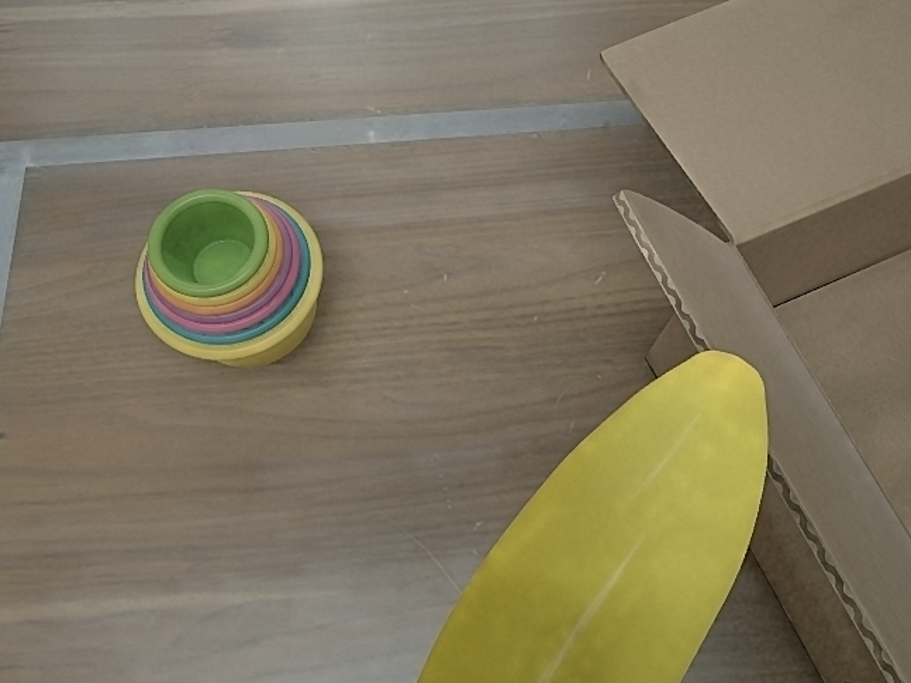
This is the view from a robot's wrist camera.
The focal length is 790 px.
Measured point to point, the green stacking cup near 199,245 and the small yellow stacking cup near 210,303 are 4 centimeters apart.
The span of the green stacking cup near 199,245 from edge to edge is 5 centimeters.
